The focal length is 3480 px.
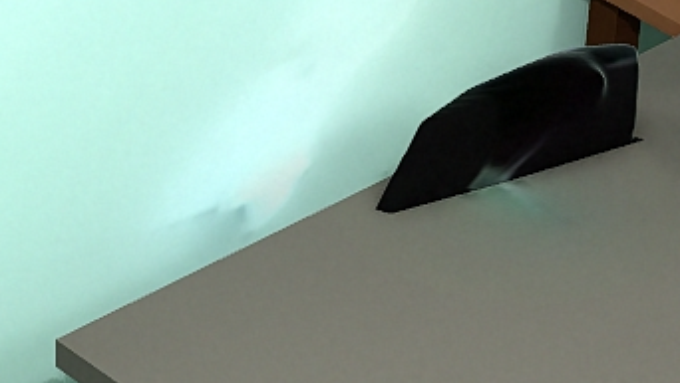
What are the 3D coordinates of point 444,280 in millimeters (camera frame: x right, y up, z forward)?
(95, -82, 3175)

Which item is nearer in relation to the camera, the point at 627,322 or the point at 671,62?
the point at 627,322

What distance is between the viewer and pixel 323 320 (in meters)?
3.114

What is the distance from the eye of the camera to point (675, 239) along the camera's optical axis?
10.660 feet

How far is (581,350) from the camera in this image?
3.094 m

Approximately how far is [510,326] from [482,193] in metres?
0.216

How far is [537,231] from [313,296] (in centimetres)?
24.1

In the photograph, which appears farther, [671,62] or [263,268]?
[671,62]

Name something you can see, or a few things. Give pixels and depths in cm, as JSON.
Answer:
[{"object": "black bag", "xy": [513, 120], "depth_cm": 331.8}]

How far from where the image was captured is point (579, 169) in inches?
131.54

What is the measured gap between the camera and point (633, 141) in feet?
11.108

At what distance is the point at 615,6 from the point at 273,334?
0.758 meters

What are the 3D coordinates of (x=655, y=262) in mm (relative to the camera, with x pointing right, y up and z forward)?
(291, -66, 3215)

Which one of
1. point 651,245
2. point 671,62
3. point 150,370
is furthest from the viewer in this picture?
point 671,62

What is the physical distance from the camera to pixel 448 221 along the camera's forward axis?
10.683ft

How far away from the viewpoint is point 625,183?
3.325 meters

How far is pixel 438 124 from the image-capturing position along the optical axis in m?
3.287

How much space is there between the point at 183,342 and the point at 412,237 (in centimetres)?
27.3
